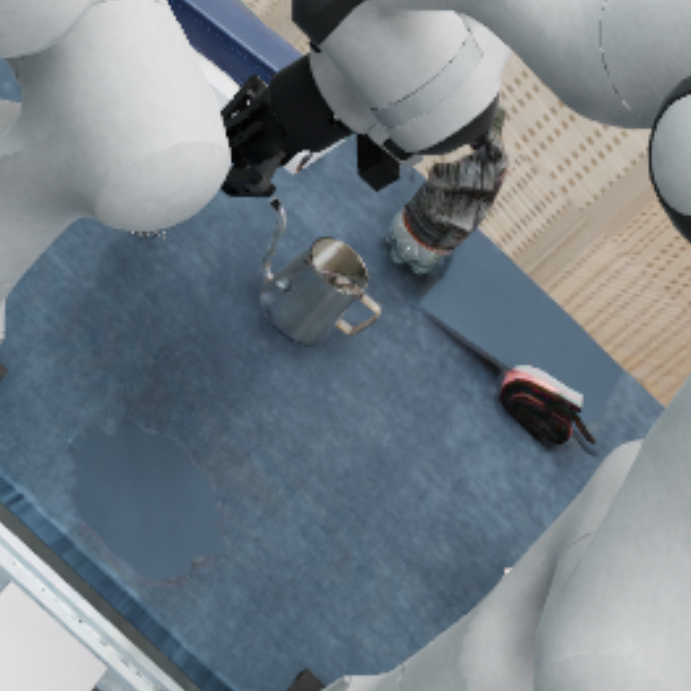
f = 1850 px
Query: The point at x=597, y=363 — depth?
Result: The camera is 1.98 m from the point at x=597, y=363.
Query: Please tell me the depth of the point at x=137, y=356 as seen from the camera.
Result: I'd say 1.57 m.
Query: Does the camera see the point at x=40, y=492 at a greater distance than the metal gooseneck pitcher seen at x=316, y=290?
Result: no
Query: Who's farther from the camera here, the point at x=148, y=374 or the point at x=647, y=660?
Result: It's the point at x=148, y=374.
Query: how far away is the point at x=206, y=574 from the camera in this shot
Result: Estimated at 1.48 m.
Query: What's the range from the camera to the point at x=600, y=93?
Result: About 1.16 m.
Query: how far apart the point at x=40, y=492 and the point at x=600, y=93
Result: Approximately 0.55 m.
